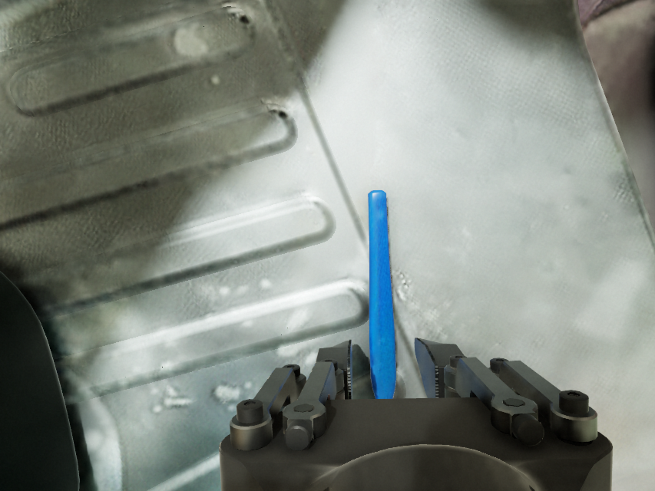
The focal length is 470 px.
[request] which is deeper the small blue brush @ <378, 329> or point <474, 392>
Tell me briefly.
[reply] The small blue brush @ <378, 329> is deeper.
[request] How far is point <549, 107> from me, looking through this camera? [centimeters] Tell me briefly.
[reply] Estimated at 22.9 cm.
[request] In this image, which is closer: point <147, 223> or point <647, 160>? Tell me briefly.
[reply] Closer: point <147, 223>
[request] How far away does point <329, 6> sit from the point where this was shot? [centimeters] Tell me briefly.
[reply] It's about 23.0 cm away.
